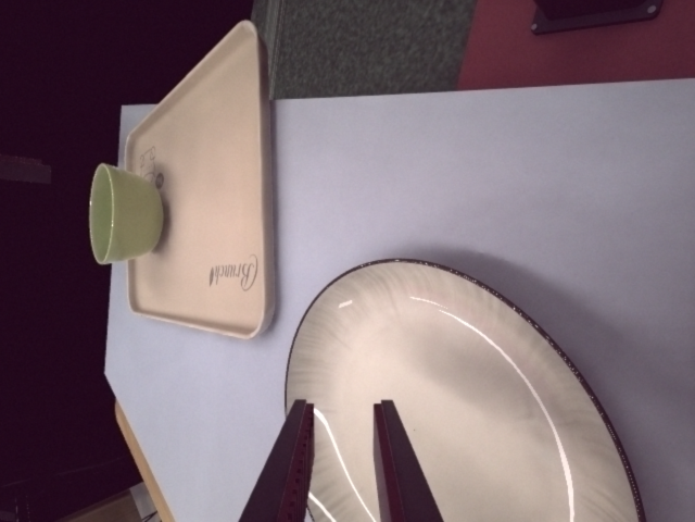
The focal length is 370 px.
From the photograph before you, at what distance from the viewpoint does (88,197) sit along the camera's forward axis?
4.148ft

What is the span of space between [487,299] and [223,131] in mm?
310

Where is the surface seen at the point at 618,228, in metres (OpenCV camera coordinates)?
(0.103, -0.012, 0.139)

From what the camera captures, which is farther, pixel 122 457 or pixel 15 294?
pixel 122 457

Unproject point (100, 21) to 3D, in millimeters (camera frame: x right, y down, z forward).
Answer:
(-772, -748, 1147)

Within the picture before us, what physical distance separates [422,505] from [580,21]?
2.699 feet

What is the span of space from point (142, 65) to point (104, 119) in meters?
0.226

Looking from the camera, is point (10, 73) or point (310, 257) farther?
point (10, 73)

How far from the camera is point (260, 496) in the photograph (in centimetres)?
8.9

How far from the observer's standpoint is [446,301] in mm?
174

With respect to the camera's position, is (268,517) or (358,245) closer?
(268,517)

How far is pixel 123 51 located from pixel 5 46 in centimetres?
29.9

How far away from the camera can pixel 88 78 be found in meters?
1.174

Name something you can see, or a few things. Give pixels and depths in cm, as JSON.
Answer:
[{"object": "green ceramic bowl", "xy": [134, 216], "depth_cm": 42.3}, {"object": "beige plastic serving tray", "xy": [220, 232], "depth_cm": 36.3}]

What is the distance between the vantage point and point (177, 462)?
454mm

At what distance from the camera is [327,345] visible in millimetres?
231

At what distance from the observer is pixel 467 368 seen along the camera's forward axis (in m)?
0.173

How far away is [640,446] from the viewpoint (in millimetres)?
135
